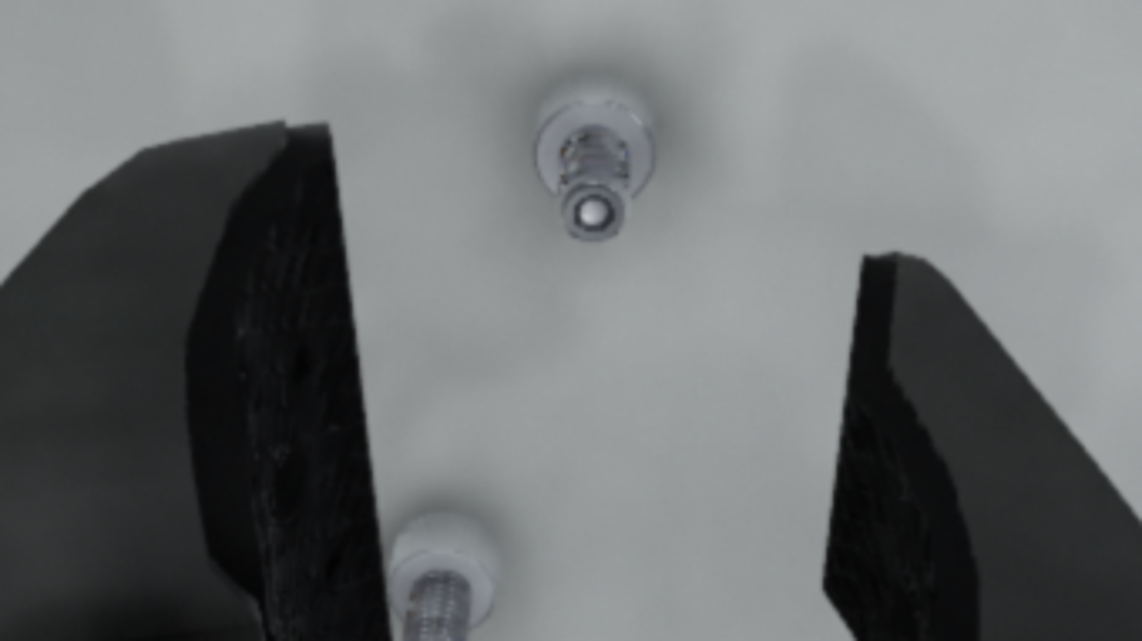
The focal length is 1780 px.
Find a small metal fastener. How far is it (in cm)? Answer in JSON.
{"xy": [616, 125], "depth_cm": 18.4}
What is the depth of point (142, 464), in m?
0.083
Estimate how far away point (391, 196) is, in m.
0.196
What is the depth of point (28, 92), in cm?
19.2
